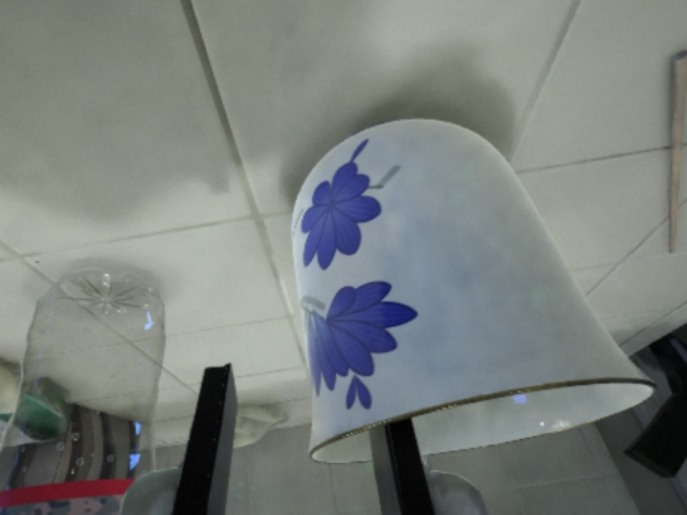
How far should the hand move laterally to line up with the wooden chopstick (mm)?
right: 128
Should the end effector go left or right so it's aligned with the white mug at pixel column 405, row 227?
right
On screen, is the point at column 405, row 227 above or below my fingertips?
Above.
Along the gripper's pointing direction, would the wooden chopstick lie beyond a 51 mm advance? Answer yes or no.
Yes.
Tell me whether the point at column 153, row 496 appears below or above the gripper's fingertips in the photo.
Below.
